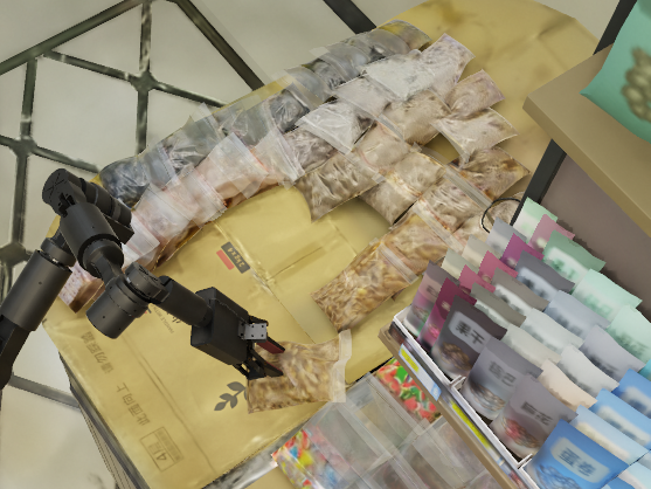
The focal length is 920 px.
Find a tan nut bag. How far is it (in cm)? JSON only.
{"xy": [307, 371], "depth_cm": 156.8}
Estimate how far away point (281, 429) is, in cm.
180.8
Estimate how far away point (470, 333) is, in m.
1.320
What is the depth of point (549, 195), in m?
1.401
